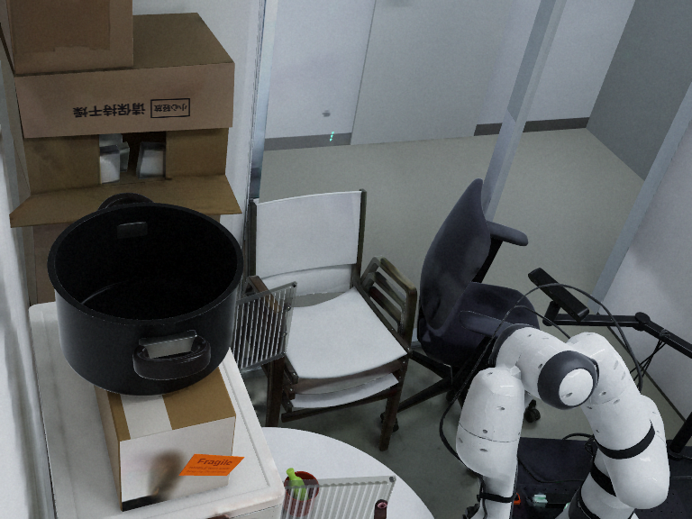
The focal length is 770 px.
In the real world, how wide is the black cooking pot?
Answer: 226 millimeters.
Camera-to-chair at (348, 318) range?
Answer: 2874 millimeters.
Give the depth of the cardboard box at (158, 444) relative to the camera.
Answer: 966 millimeters.
